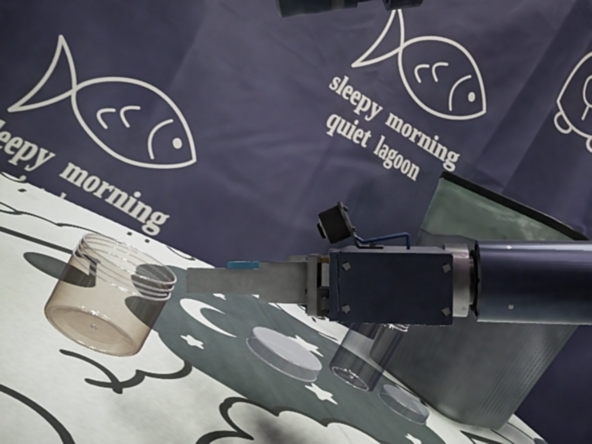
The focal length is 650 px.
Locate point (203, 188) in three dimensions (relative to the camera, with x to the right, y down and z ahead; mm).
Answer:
(-132, -48, 930)

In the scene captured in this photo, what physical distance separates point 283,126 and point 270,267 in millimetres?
548

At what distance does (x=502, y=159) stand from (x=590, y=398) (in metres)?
0.40

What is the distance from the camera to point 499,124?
105.0cm

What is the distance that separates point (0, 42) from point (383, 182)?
0.57 meters

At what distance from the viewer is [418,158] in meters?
1.04

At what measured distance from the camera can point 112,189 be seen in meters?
0.90

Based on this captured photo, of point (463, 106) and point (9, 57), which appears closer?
point (9, 57)

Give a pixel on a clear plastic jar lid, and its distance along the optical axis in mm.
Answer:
(287, 358), 653 mm

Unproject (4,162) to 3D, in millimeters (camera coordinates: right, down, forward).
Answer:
(-379, -78, 846)

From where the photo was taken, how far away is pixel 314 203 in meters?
1.00

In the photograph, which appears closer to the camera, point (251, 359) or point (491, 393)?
point (251, 359)

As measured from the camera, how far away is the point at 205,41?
86.4 cm

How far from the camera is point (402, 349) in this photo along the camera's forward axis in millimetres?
881

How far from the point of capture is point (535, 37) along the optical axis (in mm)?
1022

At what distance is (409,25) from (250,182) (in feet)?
1.09

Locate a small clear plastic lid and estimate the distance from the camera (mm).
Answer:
[399,402], 729 mm

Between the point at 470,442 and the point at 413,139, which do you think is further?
the point at 413,139

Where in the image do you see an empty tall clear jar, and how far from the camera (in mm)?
[353,364], 733 mm

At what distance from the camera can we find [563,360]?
1.08 meters
